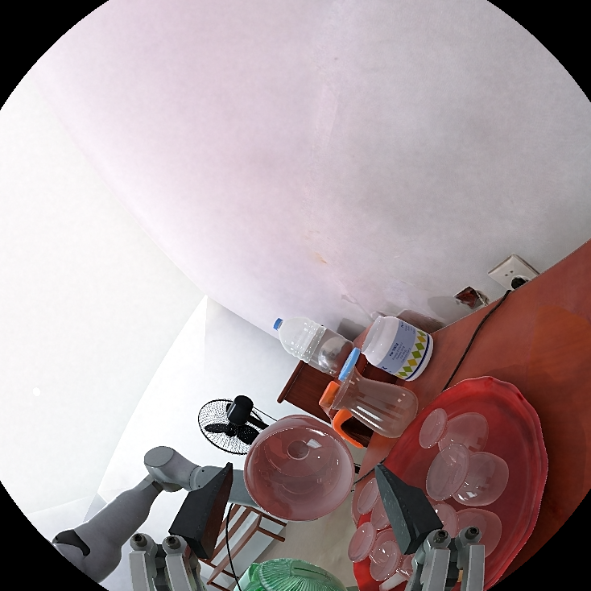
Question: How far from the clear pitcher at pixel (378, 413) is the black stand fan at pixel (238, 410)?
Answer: about 92.6 centimetres

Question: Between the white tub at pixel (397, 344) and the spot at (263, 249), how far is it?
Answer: about 61.2 centimetres

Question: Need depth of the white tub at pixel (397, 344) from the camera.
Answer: about 53.1 centimetres

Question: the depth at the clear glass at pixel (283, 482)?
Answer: about 13.8 centimetres

